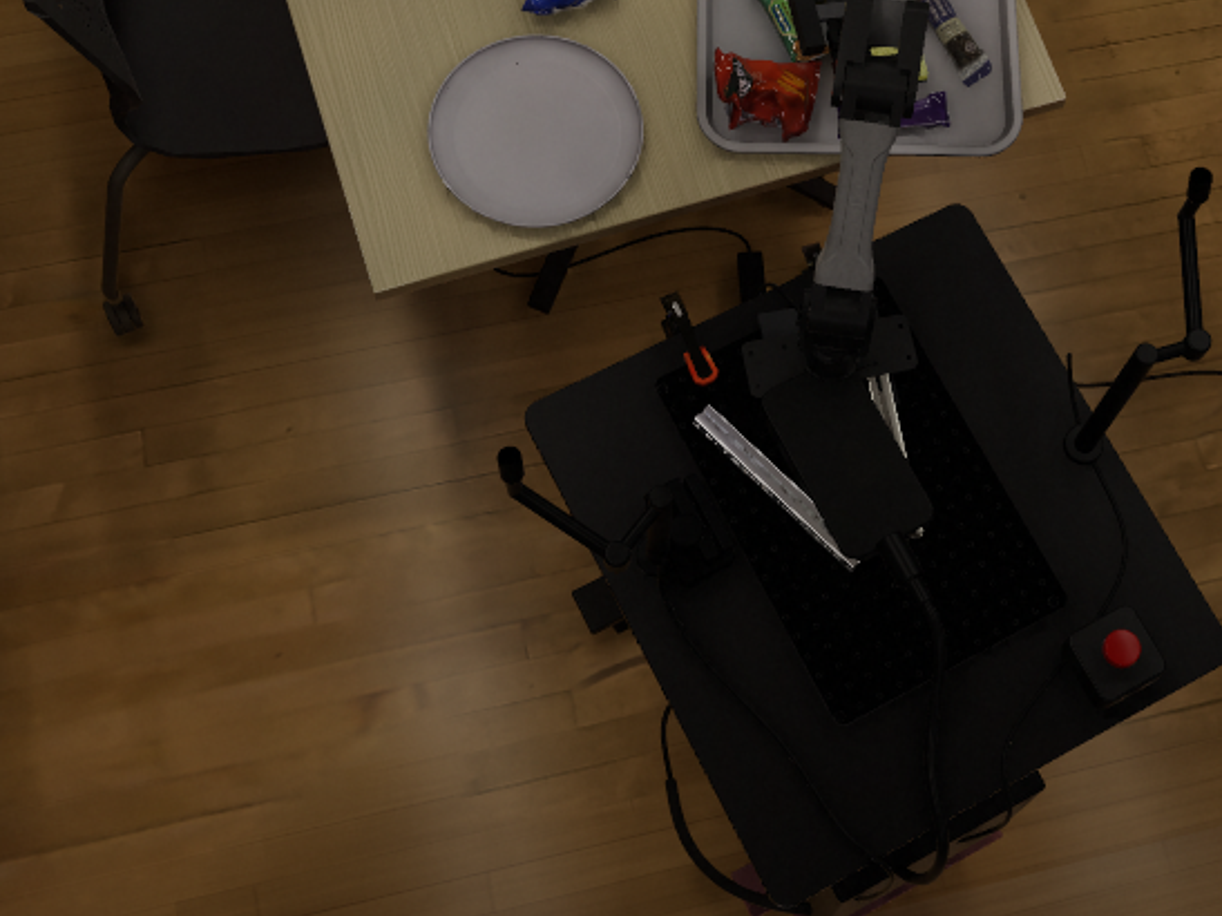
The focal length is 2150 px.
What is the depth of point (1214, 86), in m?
3.643
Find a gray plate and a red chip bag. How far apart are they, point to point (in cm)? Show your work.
Gray plate: pixel (548, 153), depth ≈ 268.6 cm
Red chip bag: pixel (742, 90), depth ≈ 265.8 cm
Offset in the image plane ≈ 25.6 cm
Depth offset = 268.6 - 265.8 = 2.8 cm
Straight-line distance = √(offset in the image plane² + depth offset²) = √(25.6² + 2.8²) = 25.8 cm
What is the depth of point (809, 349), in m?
2.451
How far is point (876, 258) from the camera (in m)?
2.612
